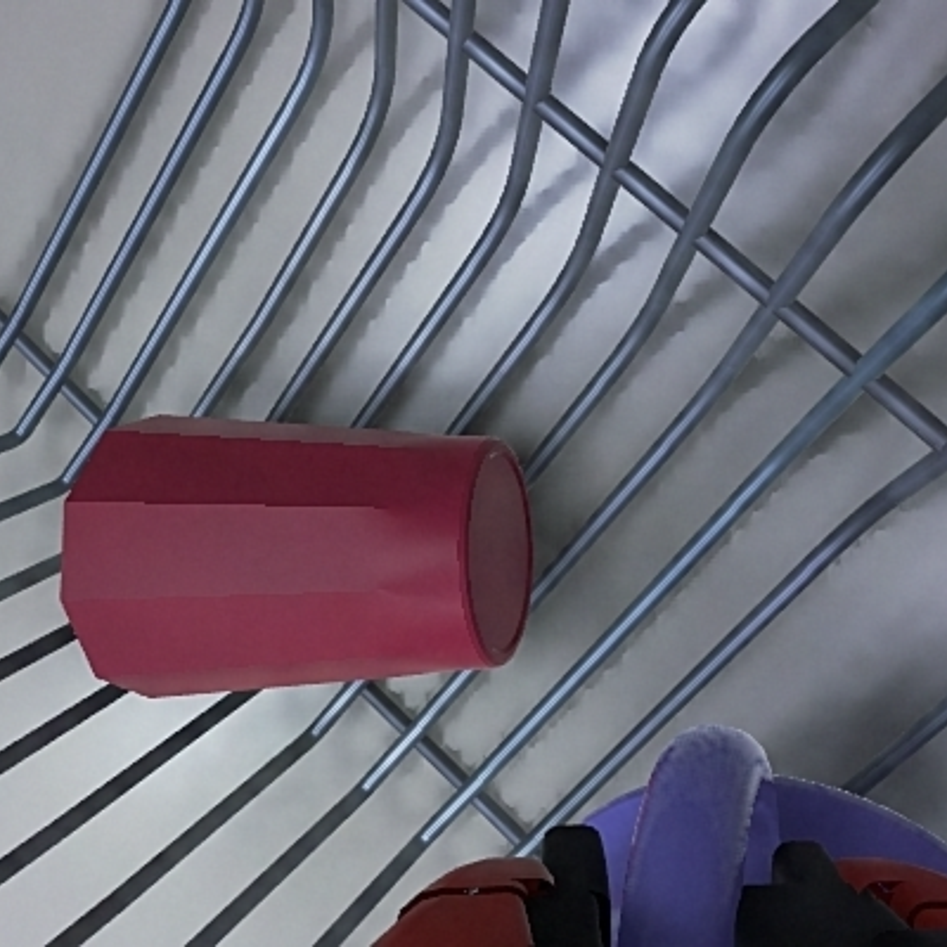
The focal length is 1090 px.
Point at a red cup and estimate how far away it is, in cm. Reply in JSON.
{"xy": [320, 571], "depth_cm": 13.6}
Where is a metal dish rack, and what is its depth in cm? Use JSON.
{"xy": [822, 39], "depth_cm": 10.6}
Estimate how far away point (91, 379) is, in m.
0.195
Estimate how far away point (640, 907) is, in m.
0.072
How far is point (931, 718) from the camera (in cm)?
14.6
